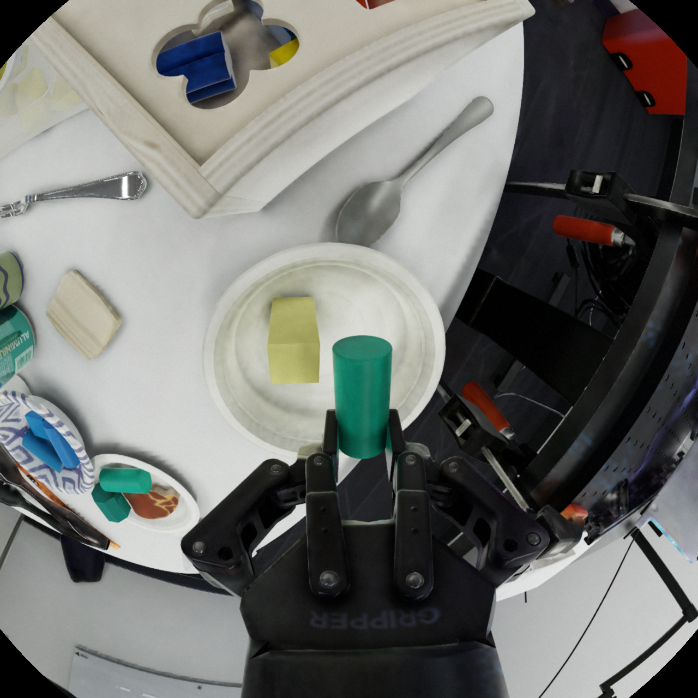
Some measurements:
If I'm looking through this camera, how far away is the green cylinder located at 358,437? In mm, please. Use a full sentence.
The green cylinder located at 358,437 has a depth from the camera of 150mm.
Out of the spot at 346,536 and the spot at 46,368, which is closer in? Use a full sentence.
Checking the spot at 346,536 against the spot at 46,368, the one with less depth is the spot at 346,536.
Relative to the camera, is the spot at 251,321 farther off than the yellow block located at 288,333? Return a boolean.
True
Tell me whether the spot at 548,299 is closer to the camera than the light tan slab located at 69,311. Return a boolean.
False
